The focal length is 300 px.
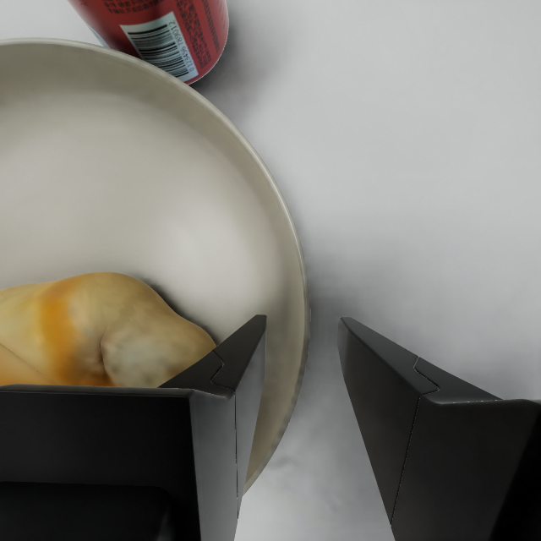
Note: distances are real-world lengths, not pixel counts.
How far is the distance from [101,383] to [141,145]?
104 millimetres

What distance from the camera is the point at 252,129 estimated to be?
0.476 ft

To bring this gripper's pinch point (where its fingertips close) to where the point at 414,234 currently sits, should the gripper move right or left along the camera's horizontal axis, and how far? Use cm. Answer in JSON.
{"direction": "right", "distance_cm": 5.7}

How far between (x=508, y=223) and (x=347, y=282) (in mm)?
81

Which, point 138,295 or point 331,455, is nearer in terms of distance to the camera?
point 138,295

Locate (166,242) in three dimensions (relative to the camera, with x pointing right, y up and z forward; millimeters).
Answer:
(-49, 13, 142)

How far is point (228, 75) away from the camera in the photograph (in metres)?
0.145

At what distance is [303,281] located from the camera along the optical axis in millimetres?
112

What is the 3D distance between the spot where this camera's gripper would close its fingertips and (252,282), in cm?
4.0

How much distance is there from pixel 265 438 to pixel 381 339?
0.069 m

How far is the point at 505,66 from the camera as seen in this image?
14.2cm

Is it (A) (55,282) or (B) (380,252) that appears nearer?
(A) (55,282)

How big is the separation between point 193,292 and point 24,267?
8.2 cm

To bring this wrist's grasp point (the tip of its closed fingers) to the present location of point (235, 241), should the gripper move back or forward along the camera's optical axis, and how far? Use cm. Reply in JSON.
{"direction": "forward", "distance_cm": 3.1}

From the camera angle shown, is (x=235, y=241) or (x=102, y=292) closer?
(x=102, y=292)

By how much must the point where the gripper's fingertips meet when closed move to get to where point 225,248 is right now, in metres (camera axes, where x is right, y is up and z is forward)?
(-0.033, 0.032, 0.031)

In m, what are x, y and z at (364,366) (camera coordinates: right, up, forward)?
(0.026, -0.026, 0.082)

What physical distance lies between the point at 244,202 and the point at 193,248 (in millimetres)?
33

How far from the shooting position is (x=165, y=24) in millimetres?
105

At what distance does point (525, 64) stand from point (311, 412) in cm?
19.4

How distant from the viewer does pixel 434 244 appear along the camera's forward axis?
14.4 centimetres

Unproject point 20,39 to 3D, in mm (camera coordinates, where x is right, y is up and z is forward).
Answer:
(-92, 85, 111)

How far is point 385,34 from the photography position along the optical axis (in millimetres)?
143

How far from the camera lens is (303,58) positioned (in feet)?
0.473

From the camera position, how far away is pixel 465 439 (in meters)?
0.046
